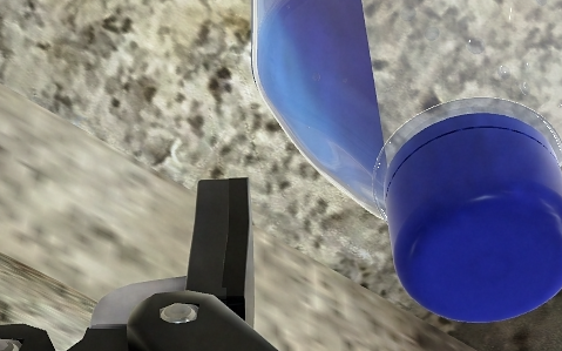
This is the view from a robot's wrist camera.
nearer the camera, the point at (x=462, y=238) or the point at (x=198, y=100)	The point at (x=462, y=238)
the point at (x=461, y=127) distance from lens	17.1 cm
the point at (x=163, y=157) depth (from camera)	37.8 cm
